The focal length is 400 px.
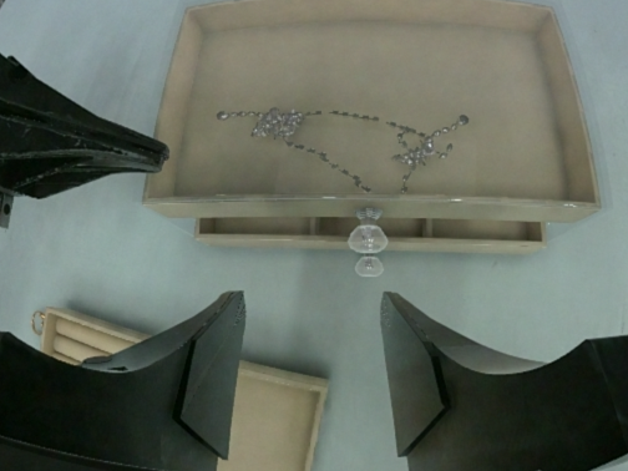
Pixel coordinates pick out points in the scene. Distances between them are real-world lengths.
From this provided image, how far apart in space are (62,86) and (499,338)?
1.534ft

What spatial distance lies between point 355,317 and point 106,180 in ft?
0.776

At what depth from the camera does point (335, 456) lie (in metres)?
0.239

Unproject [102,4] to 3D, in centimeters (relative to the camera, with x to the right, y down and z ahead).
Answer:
(-25.0, -27.4, 36.9)

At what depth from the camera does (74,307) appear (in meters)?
0.289

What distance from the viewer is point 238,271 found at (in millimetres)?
276

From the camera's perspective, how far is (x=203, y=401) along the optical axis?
0.093 metres

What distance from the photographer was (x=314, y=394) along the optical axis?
0.247 meters

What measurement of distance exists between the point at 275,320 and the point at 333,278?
0.049m

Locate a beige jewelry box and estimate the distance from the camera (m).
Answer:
[347,125], 0.175 m

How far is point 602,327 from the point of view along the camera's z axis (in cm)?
23.1

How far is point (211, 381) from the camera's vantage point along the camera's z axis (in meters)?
0.101

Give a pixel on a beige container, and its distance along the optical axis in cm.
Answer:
(360, 239), 17.5 cm

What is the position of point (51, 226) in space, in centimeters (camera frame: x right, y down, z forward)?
(-24.0, -1.1, 30.9)

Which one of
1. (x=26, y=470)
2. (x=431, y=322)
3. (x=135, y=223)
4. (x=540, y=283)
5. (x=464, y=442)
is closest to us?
(x=26, y=470)

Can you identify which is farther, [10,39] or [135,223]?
[10,39]

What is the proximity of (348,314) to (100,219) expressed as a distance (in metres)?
0.218

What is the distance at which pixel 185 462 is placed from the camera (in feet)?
0.271

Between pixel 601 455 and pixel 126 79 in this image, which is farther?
pixel 126 79
